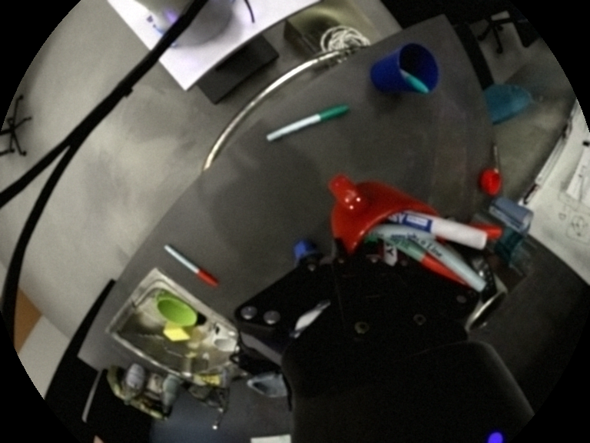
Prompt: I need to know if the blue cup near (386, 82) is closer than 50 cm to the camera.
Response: Yes.

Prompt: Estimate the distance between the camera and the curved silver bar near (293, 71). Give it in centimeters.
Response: About 35.7 cm.

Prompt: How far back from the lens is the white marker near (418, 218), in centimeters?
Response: About 13.6 cm.

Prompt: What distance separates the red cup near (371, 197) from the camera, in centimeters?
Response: About 15.9 cm.

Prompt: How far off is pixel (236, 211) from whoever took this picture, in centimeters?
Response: About 37.8 cm.

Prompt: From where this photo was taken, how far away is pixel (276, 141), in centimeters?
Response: About 33.1 cm.

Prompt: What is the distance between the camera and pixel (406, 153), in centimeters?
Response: About 35.8 cm.

